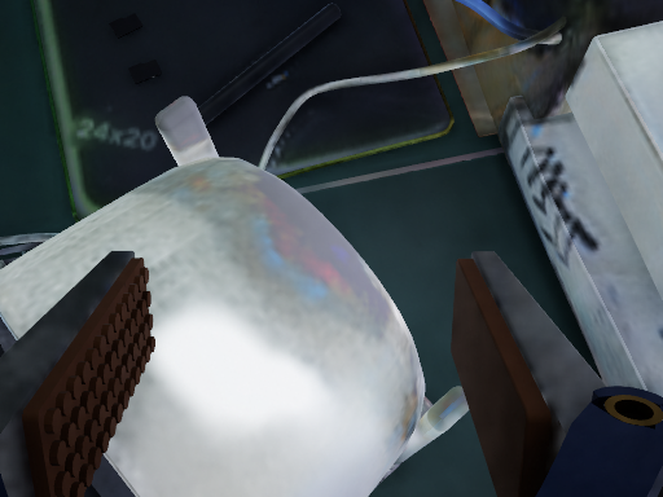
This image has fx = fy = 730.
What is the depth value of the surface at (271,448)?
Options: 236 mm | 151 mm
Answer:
151 mm
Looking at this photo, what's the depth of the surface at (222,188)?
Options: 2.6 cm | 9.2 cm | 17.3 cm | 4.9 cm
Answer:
17.3 cm
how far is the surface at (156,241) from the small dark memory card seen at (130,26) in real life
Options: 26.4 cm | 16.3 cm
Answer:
26.4 cm
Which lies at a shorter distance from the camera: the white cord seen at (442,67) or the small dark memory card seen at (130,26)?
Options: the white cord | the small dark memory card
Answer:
the white cord
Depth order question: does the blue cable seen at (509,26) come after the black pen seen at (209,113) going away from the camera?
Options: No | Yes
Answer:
No
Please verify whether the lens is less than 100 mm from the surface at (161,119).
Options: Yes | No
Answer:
No
